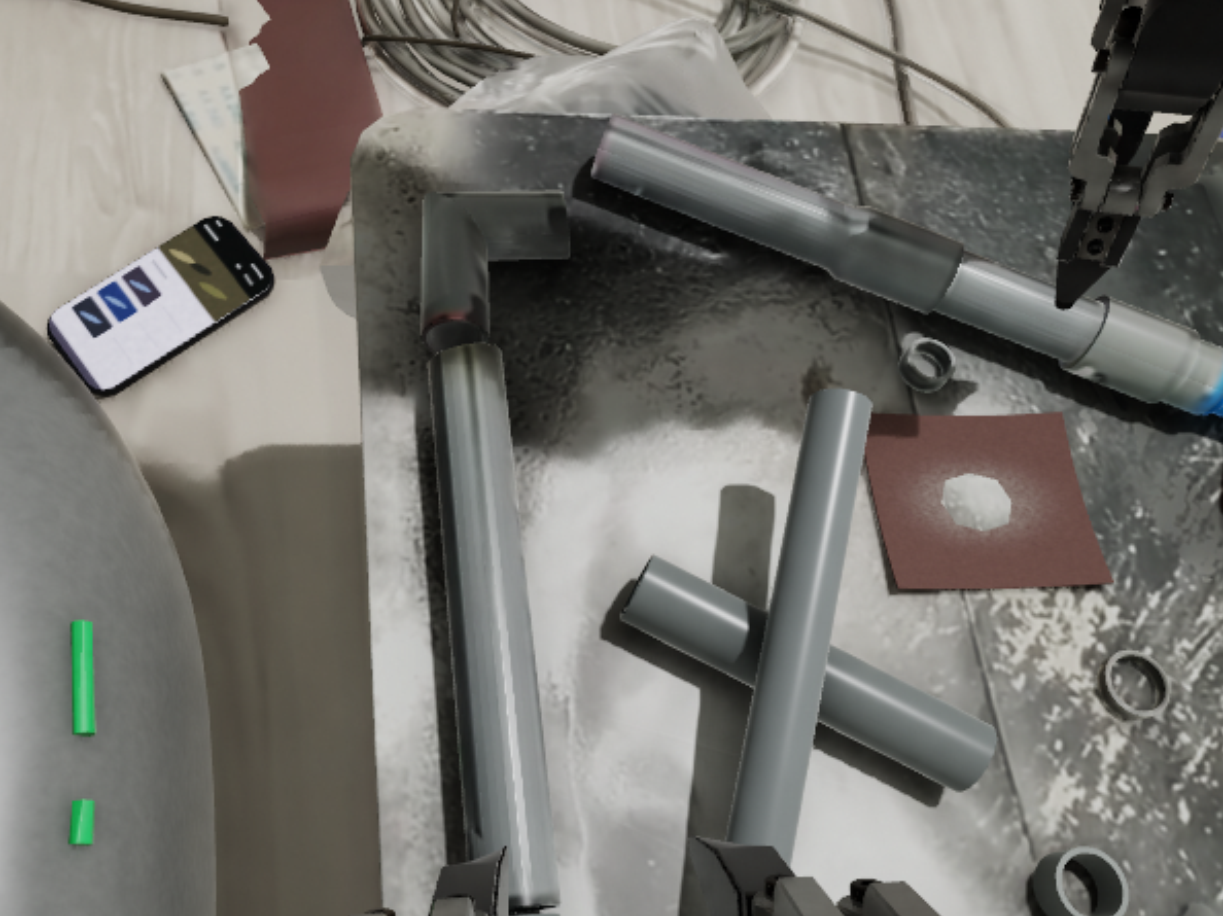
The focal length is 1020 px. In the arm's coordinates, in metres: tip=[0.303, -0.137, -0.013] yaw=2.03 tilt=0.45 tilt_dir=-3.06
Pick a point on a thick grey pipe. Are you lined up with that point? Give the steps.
Thick grey pipe: at (458, 402)
Going straight down, the gripper lands at: (541, 887)
Error right in the picture ≈ -0.019 m
Error up in the picture ≈ 0.172 m
Picture right, in the arm's axes = (cos(yaw), sin(yaw)) = (cos(2.03), sin(2.03)) = (-0.443, 0.896)
Picture up, in the arm's axes = (-sin(yaw), cos(yaw)) = (-0.896, -0.443)
Move = error right × picture right + error up × picture up = -0.019 × (-0.443, 0.896) + 0.172 × (-0.896, -0.443) = (-0.146, -0.093) m
New position = tip + move = (0.303, -0.137) + (-0.146, -0.093) = (0.157, -0.230) m
Length of the move = √((-0.146)² + (-0.093)²) = 0.173 m
Lined up (within 0.02 m)? 0.173 ≥ 0.02, so no
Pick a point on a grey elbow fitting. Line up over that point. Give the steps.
Grey elbow fitting: at (472, 235)
Going straight down, the gripper lands at: (541, 887)
Error right in the picture ≈ -0.010 m
Error up in the picture ≈ 0.248 m
Picture right, in the arm's axes = (cos(yaw), sin(yaw)) = (cos(2.03), sin(2.03)) = (-0.443, 0.896)
Picture up, in the arm's axes = (-sin(yaw), cos(yaw)) = (-0.896, -0.443)
Move = error right × picture right + error up × picture up = -0.010 × (-0.443, 0.896) + 0.248 × (-0.896, -0.443) = (-0.218, -0.119) m
New position = tip + move = (0.303, -0.137) + (-0.218, -0.119) = (0.085, -0.256) m
Length of the move = √((-0.218)² + (-0.119)²) = 0.248 m
Lined up before the move (within 0.02 m)? 0.248 ≥ 0.02, so no
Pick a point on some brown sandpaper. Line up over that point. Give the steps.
Brown sandpaper: at (941, 552)
Going straight down, the gripper lands at: (541, 887)
Error right in the picture ≈ 0.174 m
Error up in the picture ≈ 0.124 m
Picture right, in the arm's axes = (cos(yaw), sin(yaw)) = (cos(2.03), sin(2.03)) = (-0.443, 0.896)
Picture up, in the arm's axes = (-sin(yaw), cos(yaw)) = (-0.896, -0.443)
Move = error right × picture right + error up × picture up = 0.174 × (-0.443, 0.896) + 0.124 × (-0.896, -0.443) = (-0.188, 0.101) m
New position = tip + move = (0.303, -0.137) + (-0.188, 0.101) = (0.115, -0.036) m
Length of the move = √((-0.188)² + 0.101²) = 0.213 m
Lined up before the move (within 0.02 m)? 0.213 ≥ 0.02, so no
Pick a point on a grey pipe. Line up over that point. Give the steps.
Grey pipe: at (950, 283)
Going straight down, the gripper lands at: (541, 887)
Error right in the picture ≈ 0.188 m
Error up in the picture ≈ 0.234 m
Picture right, in the arm's axes = (cos(yaw), sin(yaw)) = (cos(2.03), sin(2.03)) = (-0.443, 0.896)
Picture up, in the arm's axes = (-sin(yaw), cos(yaw)) = (-0.896, -0.443)
Move = error right × picture right + error up × picture up = 0.188 × (-0.443, 0.896) + 0.234 × (-0.896, -0.443) = (-0.293, 0.065) m
New position = tip + move = (0.303, -0.137) + (-0.293, 0.065) = (0.010, -0.072) m
Length of the move = √((-0.293)² + 0.065²) = 0.300 m
Lined up before the move (within 0.02 m)? 0.300 ≥ 0.02, so no
